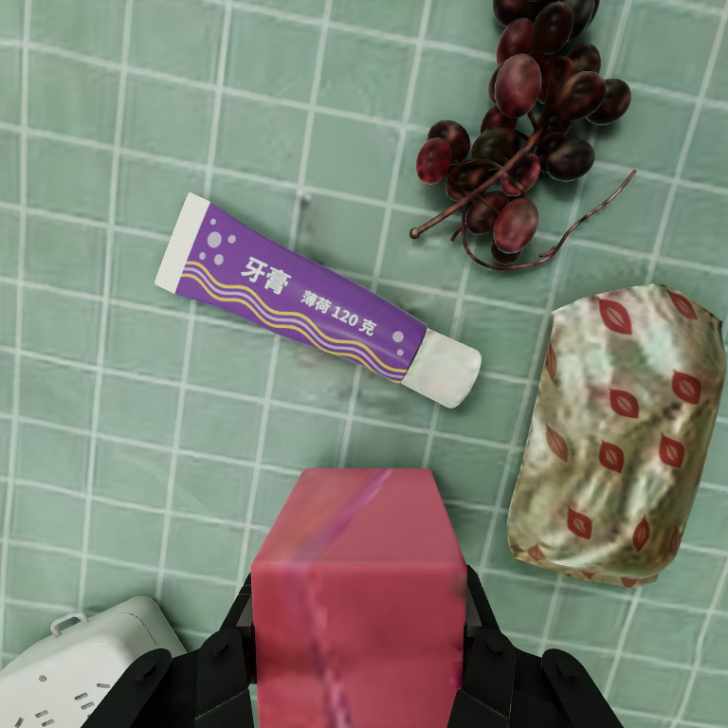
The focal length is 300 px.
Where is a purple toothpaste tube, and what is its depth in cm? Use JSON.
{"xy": [371, 327], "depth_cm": 13.7}
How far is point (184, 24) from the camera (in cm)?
15.0
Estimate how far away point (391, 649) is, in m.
0.10
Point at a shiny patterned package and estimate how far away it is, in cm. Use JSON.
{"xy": [612, 506], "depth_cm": 14.4}
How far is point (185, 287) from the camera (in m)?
0.16
